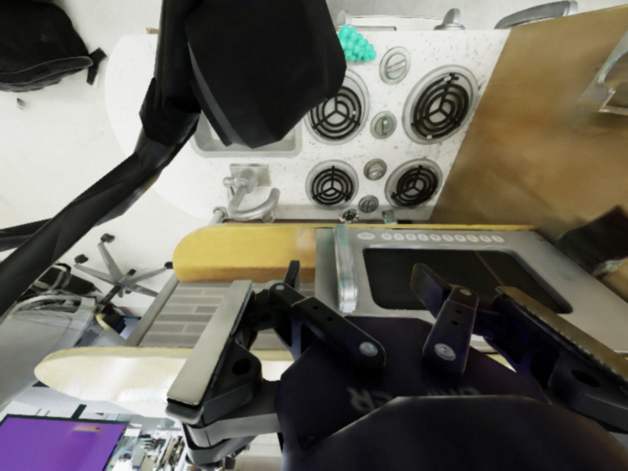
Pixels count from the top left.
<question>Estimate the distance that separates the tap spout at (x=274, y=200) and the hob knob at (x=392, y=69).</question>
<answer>approx. 30.8 cm</answer>
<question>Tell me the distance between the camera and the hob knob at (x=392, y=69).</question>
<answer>approx. 35.7 cm</answer>
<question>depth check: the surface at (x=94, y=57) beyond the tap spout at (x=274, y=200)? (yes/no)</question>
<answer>yes</answer>
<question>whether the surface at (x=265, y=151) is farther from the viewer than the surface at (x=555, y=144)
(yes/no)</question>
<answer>yes</answer>
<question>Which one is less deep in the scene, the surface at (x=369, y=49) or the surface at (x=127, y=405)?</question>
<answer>the surface at (x=369, y=49)</answer>
